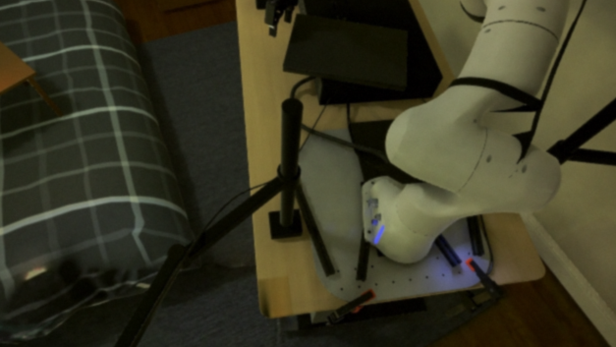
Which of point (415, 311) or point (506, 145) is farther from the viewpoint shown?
point (415, 311)

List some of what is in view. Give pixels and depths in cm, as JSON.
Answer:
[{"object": "black rectangular slab", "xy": [315, 44], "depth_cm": 99.6}]

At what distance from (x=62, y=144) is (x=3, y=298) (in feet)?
2.07

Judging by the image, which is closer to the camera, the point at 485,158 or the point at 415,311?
the point at 485,158

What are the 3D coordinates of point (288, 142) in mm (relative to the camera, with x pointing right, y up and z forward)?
(-28, 46, 506)

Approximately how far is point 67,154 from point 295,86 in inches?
42.28

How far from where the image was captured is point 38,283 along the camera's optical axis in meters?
1.20

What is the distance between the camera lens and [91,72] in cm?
171.4

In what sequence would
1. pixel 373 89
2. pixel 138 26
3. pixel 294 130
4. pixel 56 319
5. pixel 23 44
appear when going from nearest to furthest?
pixel 294 130 → pixel 373 89 → pixel 56 319 → pixel 23 44 → pixel 138 26

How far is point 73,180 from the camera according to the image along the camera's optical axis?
4.568 ft

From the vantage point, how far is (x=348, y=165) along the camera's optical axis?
92.8cm

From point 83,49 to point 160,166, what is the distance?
0.79 metres

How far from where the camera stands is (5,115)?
1532 mm

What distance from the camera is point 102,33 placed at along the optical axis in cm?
190.2

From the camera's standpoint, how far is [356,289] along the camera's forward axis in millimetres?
771

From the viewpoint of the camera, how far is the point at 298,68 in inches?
37.24

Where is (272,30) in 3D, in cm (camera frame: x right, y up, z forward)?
(-9.9, 40.1, 98.0)

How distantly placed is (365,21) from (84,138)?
125.7 centimetres
